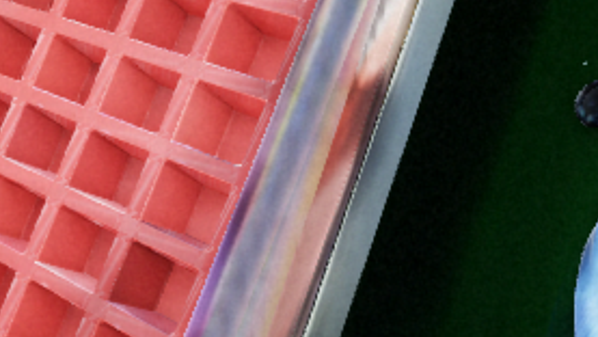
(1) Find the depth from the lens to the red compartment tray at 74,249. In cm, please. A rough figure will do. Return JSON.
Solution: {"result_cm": 71}
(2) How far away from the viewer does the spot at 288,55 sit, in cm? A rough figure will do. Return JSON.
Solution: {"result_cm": 63}
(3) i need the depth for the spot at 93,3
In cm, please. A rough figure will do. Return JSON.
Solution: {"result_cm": 78}
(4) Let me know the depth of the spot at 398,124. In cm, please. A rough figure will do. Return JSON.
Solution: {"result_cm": 72}
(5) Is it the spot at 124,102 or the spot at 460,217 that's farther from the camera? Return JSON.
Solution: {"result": "spot at 460,217"}
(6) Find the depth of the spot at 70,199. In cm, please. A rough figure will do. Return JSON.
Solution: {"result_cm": 69}
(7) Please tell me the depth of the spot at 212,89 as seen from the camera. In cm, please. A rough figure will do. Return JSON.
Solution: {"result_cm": 67}
